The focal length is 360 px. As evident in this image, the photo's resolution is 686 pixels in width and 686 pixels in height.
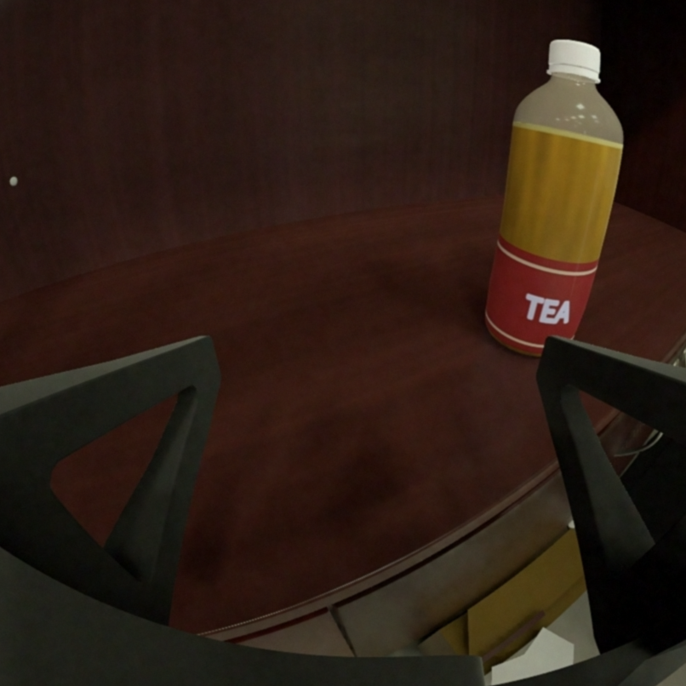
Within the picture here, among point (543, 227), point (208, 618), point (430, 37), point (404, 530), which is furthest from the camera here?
point (430, 37)

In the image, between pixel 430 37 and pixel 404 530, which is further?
pixel 430 37

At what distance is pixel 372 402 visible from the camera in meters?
0.189

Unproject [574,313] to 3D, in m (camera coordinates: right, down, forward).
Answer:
(0.136, -0.015, 0.184)

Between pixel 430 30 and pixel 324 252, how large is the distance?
13.52 inches

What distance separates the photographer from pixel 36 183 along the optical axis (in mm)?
268

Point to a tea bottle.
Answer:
[557,129]

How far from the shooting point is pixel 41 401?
0.038 m

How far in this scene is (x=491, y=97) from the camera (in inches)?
17.03

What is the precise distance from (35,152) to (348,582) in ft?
1.489

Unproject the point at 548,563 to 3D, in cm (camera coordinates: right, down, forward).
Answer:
(38.5, 44.0, 54.0)

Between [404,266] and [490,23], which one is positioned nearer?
[404,266]

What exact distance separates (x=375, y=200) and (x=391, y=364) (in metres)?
0.323

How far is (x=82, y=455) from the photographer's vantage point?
0.514 feet

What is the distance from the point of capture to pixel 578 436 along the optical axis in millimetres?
71

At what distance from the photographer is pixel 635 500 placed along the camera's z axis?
2.480 ft

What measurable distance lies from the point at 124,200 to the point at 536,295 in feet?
1.315

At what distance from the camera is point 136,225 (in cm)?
35.1
